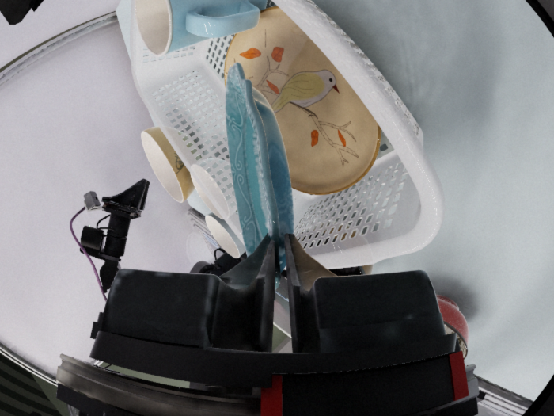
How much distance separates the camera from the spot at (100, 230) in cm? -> 52.3
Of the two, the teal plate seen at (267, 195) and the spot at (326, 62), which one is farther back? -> spot at (326, 62)
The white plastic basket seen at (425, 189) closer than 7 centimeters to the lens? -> no
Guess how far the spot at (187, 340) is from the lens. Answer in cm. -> 3.1
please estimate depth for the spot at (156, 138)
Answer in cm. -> 43.9
